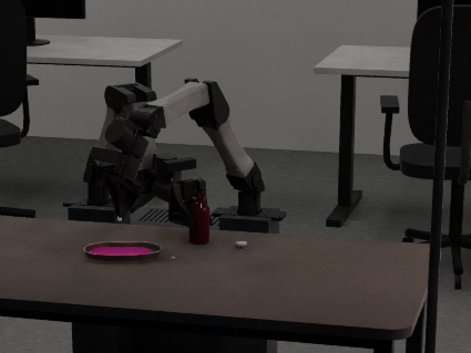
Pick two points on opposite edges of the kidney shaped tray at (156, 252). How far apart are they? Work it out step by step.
Real size ~ 19.1 cm
Edge pixels: (84, 251), (160, 251)
Size in the image = 160 - 84 = 76 px
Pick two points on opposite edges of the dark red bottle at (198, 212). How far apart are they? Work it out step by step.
Real size ~ 14.2 cm
Edge pixels: (198, 189), (198, 244)
Size in the image = 244 - 189 = 55 px
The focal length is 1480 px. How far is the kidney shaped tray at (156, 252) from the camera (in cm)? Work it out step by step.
Depth = focal length * real size / size in the image = 1480 * 19.1 / 76 = 371.9 cm
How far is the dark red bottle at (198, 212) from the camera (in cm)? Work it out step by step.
Depth = focal length * real size / size in the image = 1480 * 14.2 / 55 = 382.1 cm
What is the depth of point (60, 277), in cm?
355.5
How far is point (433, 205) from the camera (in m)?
2.827
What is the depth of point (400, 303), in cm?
334.2
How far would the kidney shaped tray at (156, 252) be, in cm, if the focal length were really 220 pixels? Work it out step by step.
Depth = focal length * real size / size in the image = 220 * 19.1 / 76 = 55.3 cm
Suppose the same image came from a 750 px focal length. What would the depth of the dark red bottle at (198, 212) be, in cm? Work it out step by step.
Depth = focal length * real size / size in the image = 750 * 14.2 / 55 = 193.6 cm
